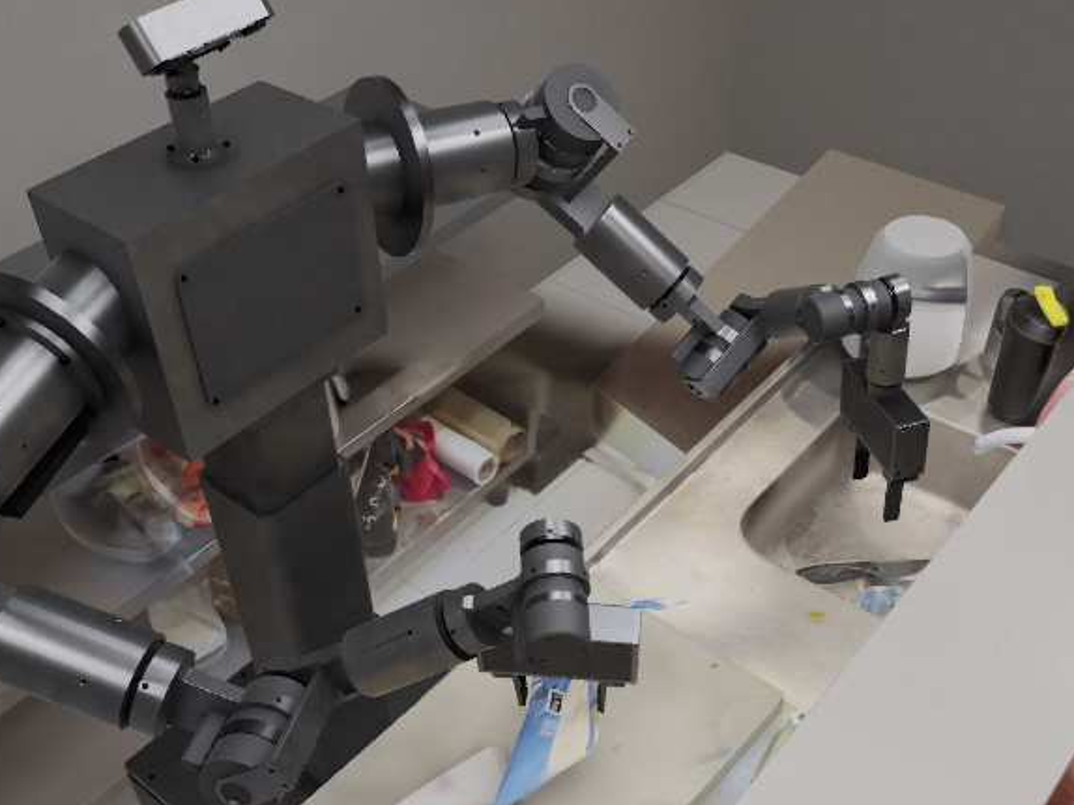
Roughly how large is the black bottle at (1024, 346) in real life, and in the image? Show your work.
Real size ~ 20.8 cm
Edge pixels: (997, 411), (1050, 286)
Size in the image = sqrt((1050 - 997)**2 + (411 - 286)**2) = 136 px
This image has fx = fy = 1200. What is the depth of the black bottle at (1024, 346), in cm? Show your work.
Depth = focal length * real size / size in the image = 1200 * 20.8 / 136 = 183.5 cm
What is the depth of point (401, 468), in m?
2.821
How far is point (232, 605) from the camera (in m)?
2.531
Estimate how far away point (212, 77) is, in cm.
250.3
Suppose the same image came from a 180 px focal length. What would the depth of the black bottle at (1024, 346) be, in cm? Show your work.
Depth = focal length * real size / size in the image = 180 * 20.8 / 136 = 27.5 cm
